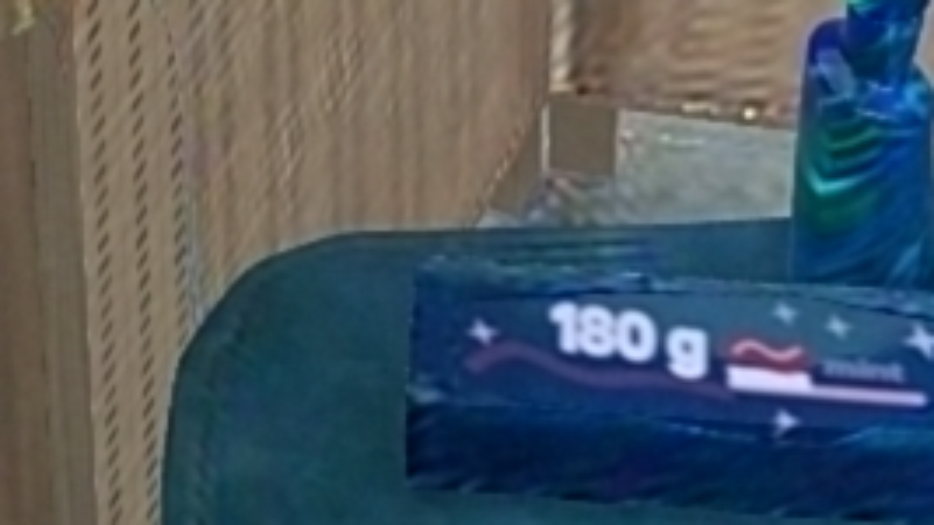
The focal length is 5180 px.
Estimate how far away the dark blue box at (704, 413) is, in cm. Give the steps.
Actual size ≈ 6.2 cm
Endpoints: (697, 510), (714, 280)
Size in pixels = √((714 − 697)² + (510 − 280)²) = 231 px
Distance from the camera = focal length × actual size / size in pixels = 5180 × 6.2 / 231 = 139.0 cm
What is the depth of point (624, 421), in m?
1.37
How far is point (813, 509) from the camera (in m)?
1.40
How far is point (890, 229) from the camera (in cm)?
140.8
